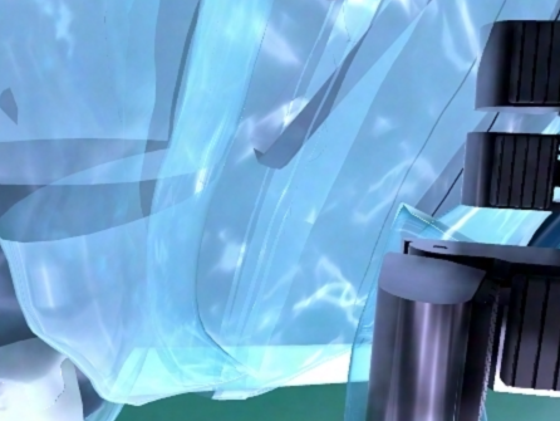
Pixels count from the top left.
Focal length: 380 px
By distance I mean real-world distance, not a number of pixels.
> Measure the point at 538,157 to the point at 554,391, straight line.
~6.6 centimetres
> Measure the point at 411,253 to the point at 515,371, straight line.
~2.8 centimetres
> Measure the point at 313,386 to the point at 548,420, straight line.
~33.3 centimetres
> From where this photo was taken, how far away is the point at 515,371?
6.2 centimetres or so.
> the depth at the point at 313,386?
Maybe 26.2 centimetres.
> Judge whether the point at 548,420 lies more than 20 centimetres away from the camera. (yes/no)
Yes
